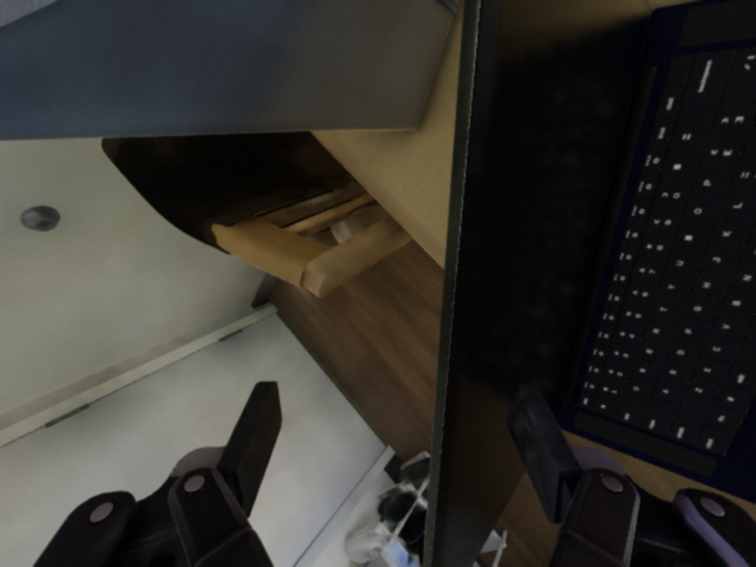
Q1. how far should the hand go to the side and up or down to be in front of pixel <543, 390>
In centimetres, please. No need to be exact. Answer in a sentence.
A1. To line the gripper up with pixel <543, 390>, it should move 12 centimetres to the right and 9 centimetres down.

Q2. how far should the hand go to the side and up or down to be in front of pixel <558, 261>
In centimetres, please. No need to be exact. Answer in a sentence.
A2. To line the gripper up with pixel <558, 261>, it should move 10 centimetres to the right and 3 centimetres up.

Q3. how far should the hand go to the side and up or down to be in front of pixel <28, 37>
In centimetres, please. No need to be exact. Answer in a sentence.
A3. To line the gripper up with pixel <28, 37>, it should move 11 centimetres to the left and 12 centimetres up.

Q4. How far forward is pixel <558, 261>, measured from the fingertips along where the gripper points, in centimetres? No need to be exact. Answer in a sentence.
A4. Along the gripper's pointing direction, pixel <558, 261> lies ahead of the fingertips by 7 centimetres.

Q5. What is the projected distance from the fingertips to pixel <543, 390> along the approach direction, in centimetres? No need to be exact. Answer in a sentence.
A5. Along the gripper's pointing direction, pixel <543, 390> lies ahead of the fingertips by 10 centimetres.

